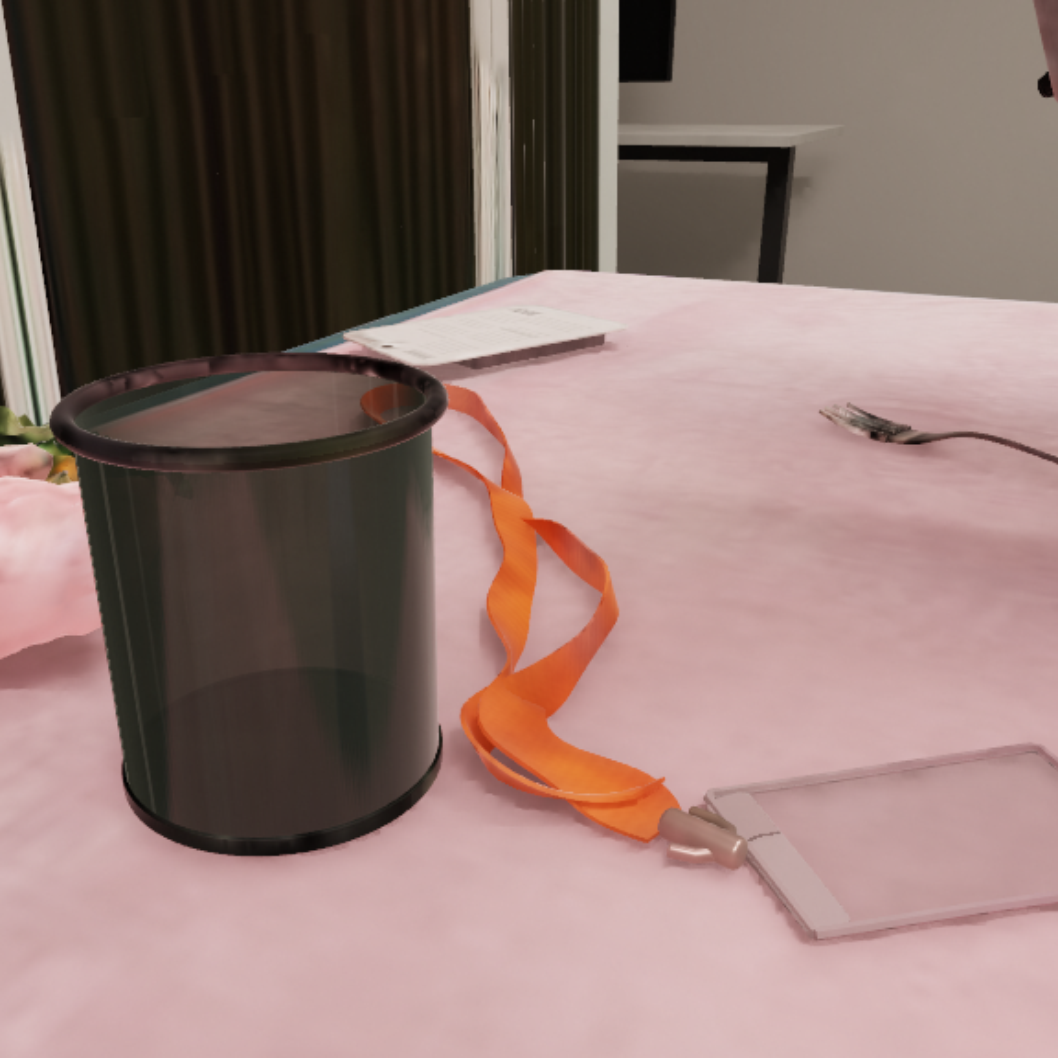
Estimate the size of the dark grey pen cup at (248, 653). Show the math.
True span ~ 13.0 cm
Edge pixels: (248, 352), (248, 855)
Apparent span = 855 - 352 = 503 px
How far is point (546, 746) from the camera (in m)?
0.291
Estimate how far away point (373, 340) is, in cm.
72.0
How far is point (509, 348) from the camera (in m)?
0.696
